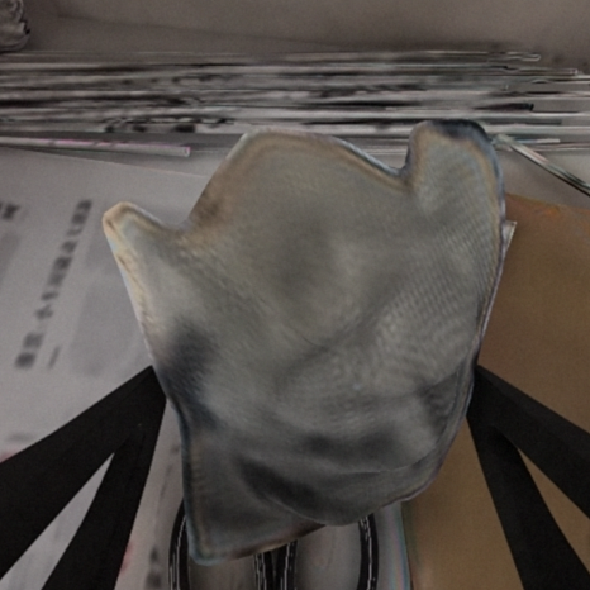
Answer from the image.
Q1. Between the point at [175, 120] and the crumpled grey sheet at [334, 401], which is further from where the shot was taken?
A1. point at [175, 120]

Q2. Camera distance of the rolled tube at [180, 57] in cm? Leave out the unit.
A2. 25.5

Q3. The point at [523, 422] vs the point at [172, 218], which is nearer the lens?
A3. point at [523, 422]

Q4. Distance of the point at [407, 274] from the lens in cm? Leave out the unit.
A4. 8.9

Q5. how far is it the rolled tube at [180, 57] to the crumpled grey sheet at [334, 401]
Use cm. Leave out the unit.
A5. 28.6

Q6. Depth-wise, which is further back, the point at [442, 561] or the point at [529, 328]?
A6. point at [529, 328]

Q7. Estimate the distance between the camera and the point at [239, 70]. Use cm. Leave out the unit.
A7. 25.4

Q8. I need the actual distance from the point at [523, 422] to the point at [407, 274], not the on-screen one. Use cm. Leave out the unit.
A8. 3.8

